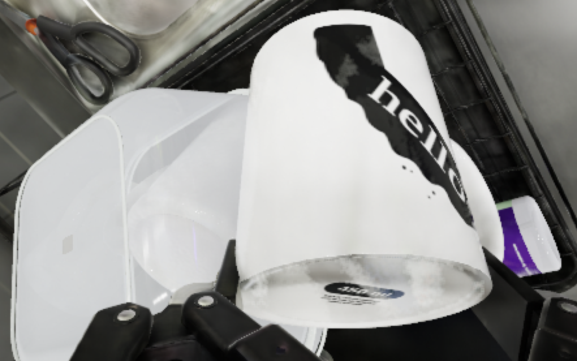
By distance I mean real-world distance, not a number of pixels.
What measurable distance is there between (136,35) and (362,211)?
30.3 cm

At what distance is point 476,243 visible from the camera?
0.393 feet

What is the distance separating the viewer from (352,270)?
0.117 m

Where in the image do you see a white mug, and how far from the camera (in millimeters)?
(377,250), 103 millimeters

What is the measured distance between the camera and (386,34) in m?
0.150

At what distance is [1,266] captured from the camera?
0.371 metres

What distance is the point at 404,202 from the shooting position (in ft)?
0.364

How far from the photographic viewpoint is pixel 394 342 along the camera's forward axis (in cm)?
29.9

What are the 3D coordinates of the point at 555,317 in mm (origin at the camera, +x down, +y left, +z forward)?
(34, -71, 107)

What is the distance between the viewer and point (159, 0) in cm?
39.6

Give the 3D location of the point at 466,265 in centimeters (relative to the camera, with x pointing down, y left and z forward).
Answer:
(2.1, -4.9, 11.0)

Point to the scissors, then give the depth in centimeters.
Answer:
(68, 61), 35.7 centimeters

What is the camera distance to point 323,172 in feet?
0.385
